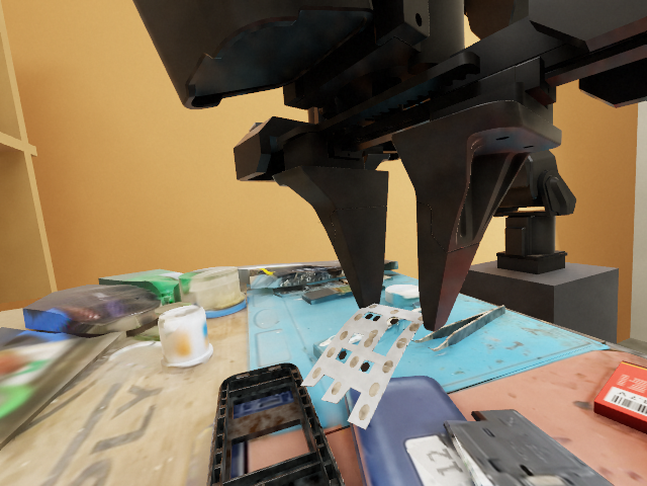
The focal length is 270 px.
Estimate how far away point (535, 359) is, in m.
0.170
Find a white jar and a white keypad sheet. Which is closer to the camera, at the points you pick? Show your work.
White jar: pixel (177, 336), depth ≈ 19.6 cm
White keypad sheet: pixel (383, 366), depth ≈ 9.3 cm
Comparison: 9.3 < 19.6
Closer to the camera: white keypad sheet
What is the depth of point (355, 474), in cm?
10.6
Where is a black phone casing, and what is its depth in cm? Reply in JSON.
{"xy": [315, 474], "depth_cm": 9.6}
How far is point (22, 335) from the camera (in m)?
0.292
